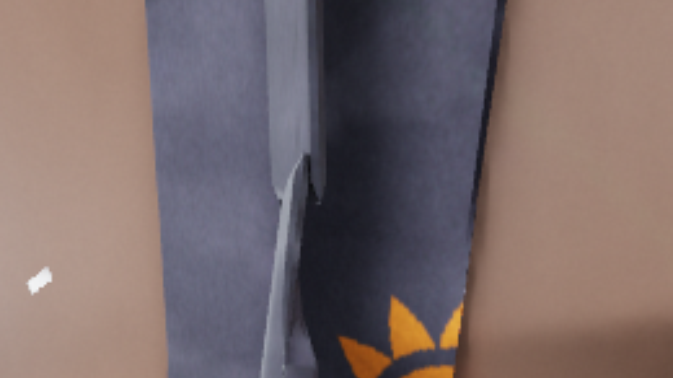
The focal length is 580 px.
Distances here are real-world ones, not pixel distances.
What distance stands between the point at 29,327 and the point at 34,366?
0.086 feet

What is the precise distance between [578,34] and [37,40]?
0.916 feet

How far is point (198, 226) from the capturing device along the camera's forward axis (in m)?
0.25

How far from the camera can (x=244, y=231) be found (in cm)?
22.7

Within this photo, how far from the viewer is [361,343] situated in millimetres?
210

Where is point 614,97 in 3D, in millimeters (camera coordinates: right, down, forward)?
(78, -24, 177)

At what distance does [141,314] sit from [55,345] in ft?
0.30

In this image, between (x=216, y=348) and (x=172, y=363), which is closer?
(x=216, y=348)

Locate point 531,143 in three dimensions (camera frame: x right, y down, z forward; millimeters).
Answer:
(60, -12, 189)

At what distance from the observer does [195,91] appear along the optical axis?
9.54 inches

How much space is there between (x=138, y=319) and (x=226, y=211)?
4.14 inches

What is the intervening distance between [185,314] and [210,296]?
0.02m

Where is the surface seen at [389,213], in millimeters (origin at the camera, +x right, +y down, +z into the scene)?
(17, 10, 201)

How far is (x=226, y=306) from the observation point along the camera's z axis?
0.24 meters

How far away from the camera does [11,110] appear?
0.35 m

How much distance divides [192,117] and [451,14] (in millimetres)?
112

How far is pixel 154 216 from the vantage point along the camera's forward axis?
11.18 inches

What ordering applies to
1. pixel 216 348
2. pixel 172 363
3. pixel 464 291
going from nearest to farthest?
pixel 464 291 → pixel 216 348 → pixel 172 363

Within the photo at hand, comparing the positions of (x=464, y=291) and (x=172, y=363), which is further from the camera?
(x=172, y=363)

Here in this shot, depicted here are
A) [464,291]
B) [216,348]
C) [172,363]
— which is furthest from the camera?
[172,363]

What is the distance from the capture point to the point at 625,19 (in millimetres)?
177

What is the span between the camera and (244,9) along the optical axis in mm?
222
